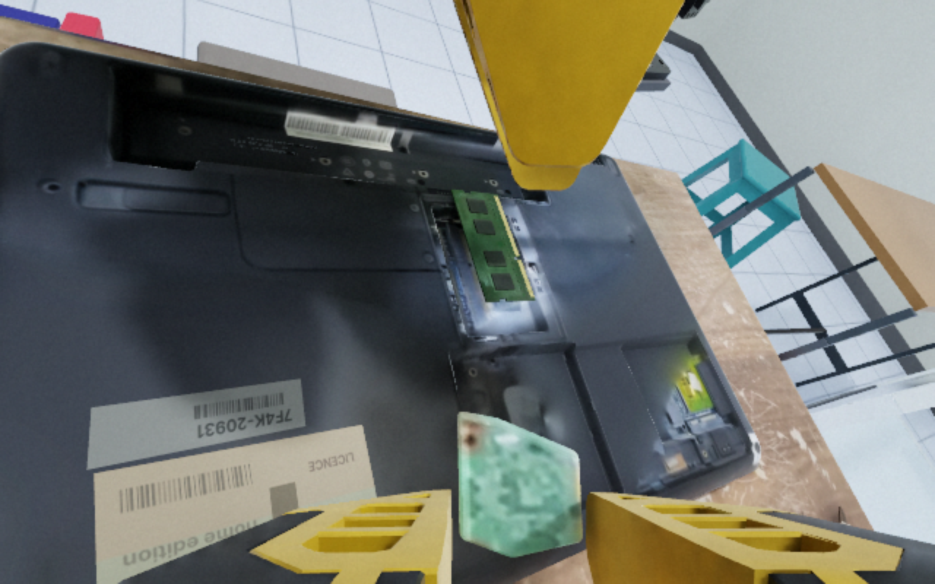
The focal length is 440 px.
Input: Camera distance of the green ram module? Answer in centimeters. Leave out the unit.
Output: 22.4
Input: State the up/down offset of the green ram module from the gripper's pointing line in the gripper's own frame. Answer in centimeters. Leave out the unit. Positive means up.
Output: +5.9
